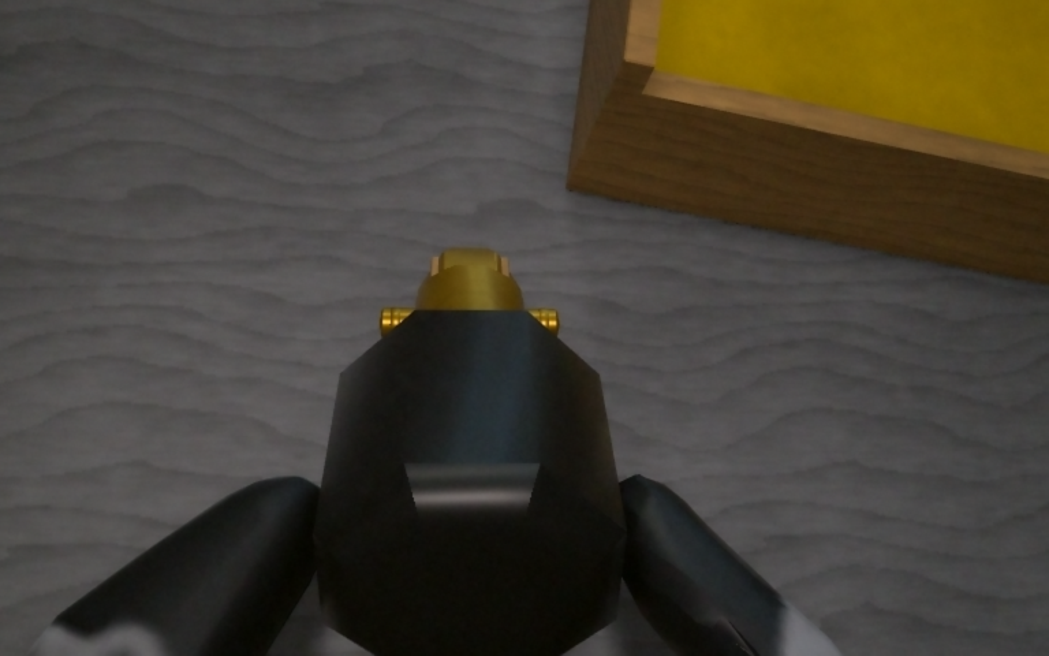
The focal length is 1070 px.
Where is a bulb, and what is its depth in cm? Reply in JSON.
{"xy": [429, 435], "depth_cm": 9.3}
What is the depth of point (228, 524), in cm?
9.6
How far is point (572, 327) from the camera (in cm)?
19.9
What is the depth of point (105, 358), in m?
0.182
